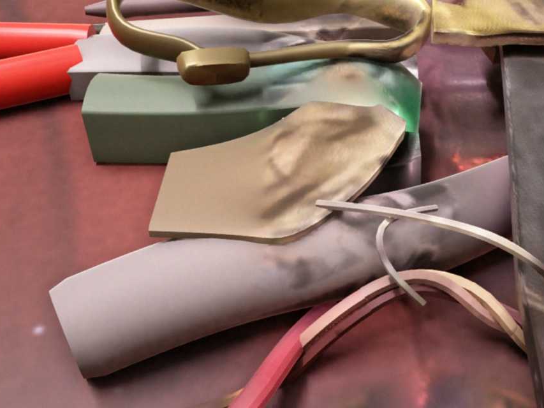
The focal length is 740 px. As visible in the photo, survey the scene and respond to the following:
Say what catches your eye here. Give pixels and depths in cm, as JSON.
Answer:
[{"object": "long rod", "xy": [145, 314], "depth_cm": 12.0}, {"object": "beige scrap", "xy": [203, 194], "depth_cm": 13.4}, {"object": "partly stripped wire", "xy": [441, 284], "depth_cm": 12.5}]

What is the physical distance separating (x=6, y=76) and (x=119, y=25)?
36mm

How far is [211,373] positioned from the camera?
0.421 ft

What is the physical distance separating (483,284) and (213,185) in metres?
0.056

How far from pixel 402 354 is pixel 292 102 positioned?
6.0 centimetres

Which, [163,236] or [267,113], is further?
[267,113]

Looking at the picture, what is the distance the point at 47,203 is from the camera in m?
0.163

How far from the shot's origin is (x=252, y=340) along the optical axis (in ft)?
0.438

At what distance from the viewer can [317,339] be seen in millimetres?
126

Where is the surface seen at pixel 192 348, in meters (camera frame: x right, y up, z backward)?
(-0.014, -0.026, -0.132)

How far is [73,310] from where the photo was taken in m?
0.118

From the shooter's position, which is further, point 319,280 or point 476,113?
point 476,113

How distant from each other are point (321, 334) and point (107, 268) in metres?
0.038

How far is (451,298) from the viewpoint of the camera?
12.8cm

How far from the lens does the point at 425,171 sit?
16.9 centimetres

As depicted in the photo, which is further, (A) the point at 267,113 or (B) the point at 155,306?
(A) the point at 267,113

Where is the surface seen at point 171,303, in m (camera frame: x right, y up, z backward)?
(-0.017, -0.016, -0.121)

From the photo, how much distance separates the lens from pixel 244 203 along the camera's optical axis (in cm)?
13.1
